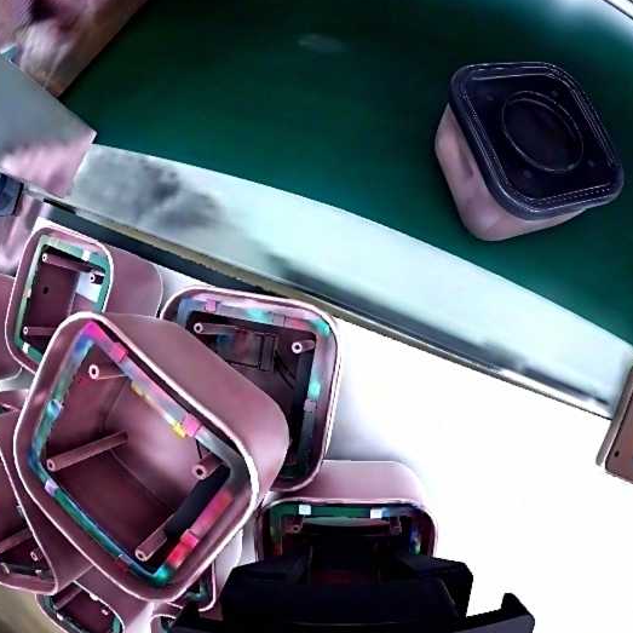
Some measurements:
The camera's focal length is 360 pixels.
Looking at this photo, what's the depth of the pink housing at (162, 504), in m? ~0.142 m
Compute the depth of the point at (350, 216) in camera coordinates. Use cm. ~20.3 cm
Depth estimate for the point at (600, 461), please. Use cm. ~16.8 cm
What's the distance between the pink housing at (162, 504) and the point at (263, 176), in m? ~0.196 m
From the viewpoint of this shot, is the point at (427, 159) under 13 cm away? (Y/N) N
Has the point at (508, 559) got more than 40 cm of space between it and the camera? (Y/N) N
